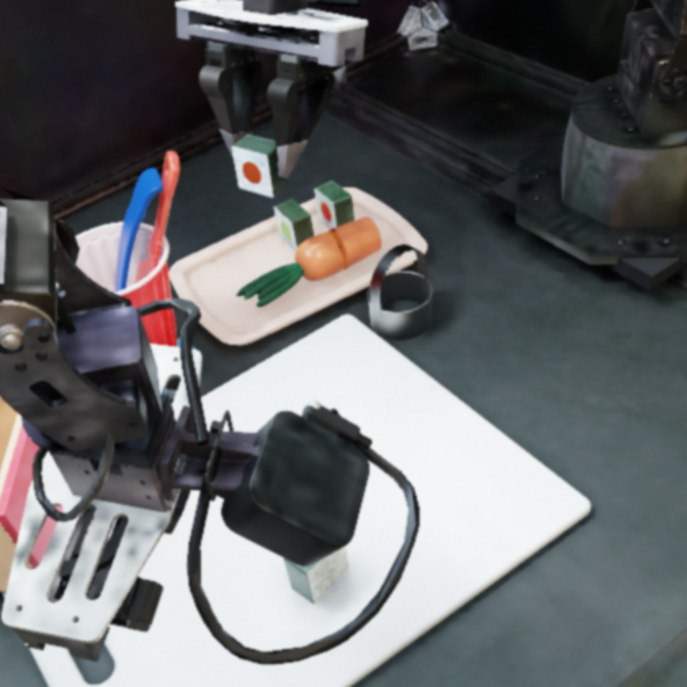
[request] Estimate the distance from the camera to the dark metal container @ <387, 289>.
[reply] 73.8 centimetres.
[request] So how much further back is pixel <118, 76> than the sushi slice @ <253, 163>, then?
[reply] I'd say 23.5 centimetres.
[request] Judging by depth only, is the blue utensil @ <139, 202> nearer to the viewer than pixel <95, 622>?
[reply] Nope.
